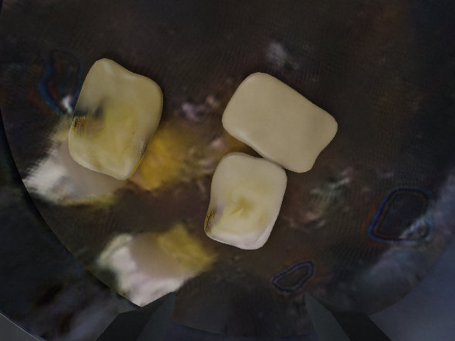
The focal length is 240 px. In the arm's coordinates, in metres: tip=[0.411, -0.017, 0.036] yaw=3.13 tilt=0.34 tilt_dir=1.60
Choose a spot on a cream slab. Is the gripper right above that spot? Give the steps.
Cream slab: pixel (248, 117)
Going straight down, the gripper lands at: (237, 230)
Offset right in the image ≈ 0.006 m
Offset up in the image ≈ 0.085 m
Image right, in the arm's axes = (cos(yaw), sin(yaw)) = (cos(3.13), sin(3.13)) = (-1.000, 0.012)
Image up, in the arm's axes = (-sin(yaw), cos(yaw)) = (-0.012, -1.000)
Move = offset right × image right + offset up × image up = 0.006 × (-1.000, 0.012) + 0.085 × (-0.012, -1.000) = (-0.007, -0.085) m
Goal = tip + move = (0.411, -0.017) + (-0.007, -0.085) = (0.404, -0.102) m
Length of the move = √((-0.007)² + (-0.085)²) = 0.085 m
Lined up (within 0.02 m)? 0.085 ≥ 0.02, so no
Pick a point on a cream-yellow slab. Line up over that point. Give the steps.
Cream-yellow slab: pixel (237, 191)
Going straight down, the gripper lands at: (237, 230)
Offset right in the image ≈ 0.000 m
Offset up in the image ≈ 0.033 m
Image right, in the arm's axes = (cos(yaw), sin(yaw)) = (cos(3.13), sin(3.13)) = (-1.000, 0.012)
Image up, in the arm's axes = (-sin(yaw), cos(yaw)) = (-0.012, -1.000)
Move = offset right × image right + offset up × image up = 0.000 × (-1.000, 0.012) + 0.033 × (-0.012, -1.000) = (0.000, -0.033) m
Goal = tip + move = (0.411, -0.017) + (0.000, -0.033) = (0.411, -0.050) m
Length of the move = √(0.000² + (-0.033)²) = 0.033 m
Lined up to begin with (within 0.02 m)? 0.033 ≥ 0.02, so no
